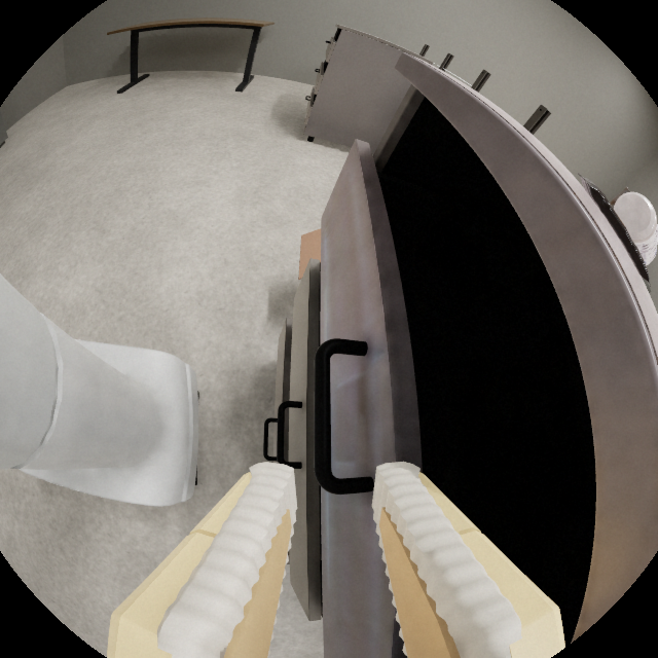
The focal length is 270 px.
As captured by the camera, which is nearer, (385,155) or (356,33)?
(385,155)

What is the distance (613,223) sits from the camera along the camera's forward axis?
143 millimetres

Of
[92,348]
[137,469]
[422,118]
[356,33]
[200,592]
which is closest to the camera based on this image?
[200,592]

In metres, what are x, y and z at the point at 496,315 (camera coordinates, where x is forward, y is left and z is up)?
(0.391, -0.274, 0.023)

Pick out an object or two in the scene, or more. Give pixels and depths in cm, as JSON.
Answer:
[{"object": "black snack bar", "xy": [591, 190], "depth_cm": 14.4}]

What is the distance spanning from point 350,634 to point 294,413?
341 mm

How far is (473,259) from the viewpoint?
377 millimetres

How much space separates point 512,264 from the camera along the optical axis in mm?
380

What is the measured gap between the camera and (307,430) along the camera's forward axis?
347 mm

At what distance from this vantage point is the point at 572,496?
29.5 cm

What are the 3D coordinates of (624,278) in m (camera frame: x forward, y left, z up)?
(0.040, -0.076, 0.013)

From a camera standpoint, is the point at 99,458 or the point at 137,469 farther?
the point at 137,469

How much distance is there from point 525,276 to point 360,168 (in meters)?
0.375

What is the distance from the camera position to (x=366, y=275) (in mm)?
196

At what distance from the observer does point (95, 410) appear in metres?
0.199

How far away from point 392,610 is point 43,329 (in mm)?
311

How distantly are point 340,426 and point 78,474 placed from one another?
60.1 centimetres

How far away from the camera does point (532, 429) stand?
0.320 meters
